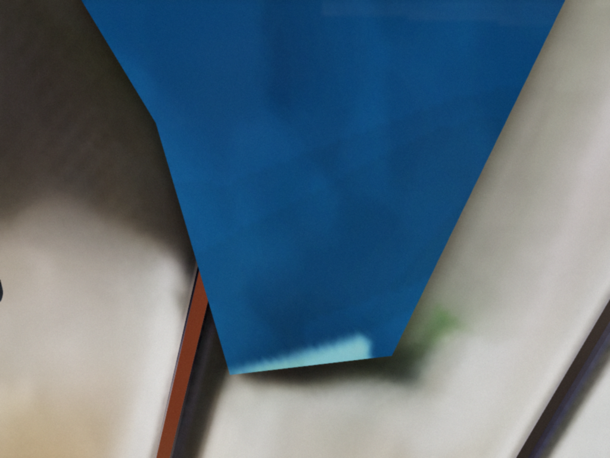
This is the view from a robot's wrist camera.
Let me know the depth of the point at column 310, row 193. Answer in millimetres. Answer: 97
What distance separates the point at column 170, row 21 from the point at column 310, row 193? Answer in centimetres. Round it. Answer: 3
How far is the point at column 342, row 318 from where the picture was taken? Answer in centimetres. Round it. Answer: 11
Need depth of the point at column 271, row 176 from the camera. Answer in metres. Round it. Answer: 0.10
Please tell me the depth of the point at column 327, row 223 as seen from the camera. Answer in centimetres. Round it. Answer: 10
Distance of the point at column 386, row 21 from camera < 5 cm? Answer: no
